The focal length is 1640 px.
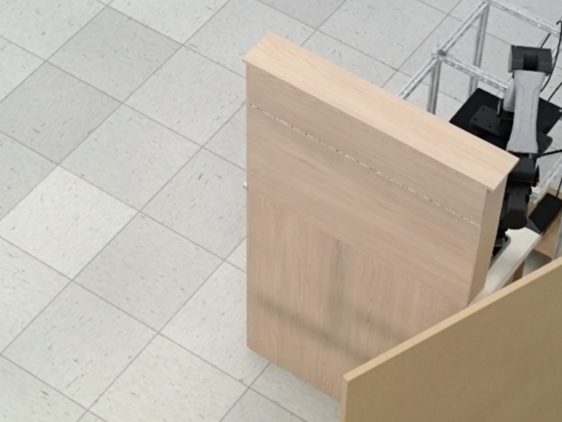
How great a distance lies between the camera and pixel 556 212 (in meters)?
4.619

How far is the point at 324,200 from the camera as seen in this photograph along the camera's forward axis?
3.771 metres

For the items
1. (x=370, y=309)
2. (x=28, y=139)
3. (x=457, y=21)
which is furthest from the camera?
(x=457, y=21)

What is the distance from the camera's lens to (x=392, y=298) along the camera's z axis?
3.870 meters

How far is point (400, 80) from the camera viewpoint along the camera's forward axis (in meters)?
5.099

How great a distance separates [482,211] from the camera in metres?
3.450

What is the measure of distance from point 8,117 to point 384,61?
117.9 cm

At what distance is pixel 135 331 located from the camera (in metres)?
4.492

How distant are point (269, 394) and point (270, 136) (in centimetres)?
91.9

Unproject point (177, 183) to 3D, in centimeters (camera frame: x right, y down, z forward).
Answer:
(-30.4, -7.9, 482.3)

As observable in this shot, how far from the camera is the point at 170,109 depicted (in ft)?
16.431

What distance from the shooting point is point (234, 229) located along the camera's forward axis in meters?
4.719

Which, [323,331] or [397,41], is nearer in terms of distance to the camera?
[323,331]

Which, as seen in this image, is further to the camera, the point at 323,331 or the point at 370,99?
the point at 323,331

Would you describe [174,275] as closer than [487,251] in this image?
No

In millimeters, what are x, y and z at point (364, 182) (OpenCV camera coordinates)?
(185, -64, 3629)

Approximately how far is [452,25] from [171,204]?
114.5cm

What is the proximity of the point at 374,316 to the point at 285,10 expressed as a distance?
160.8cm

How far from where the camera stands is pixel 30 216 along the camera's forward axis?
4.738 metres

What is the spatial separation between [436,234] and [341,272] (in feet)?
1.312

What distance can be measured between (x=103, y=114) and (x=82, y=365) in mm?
912

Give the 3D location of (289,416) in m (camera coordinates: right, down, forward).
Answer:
(0.022, 0.540, 4.329)

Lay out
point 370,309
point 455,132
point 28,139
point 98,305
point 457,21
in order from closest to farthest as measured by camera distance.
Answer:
point 455,132 → point 370,309 → point 98,305 → point 28,139 → point 457,21
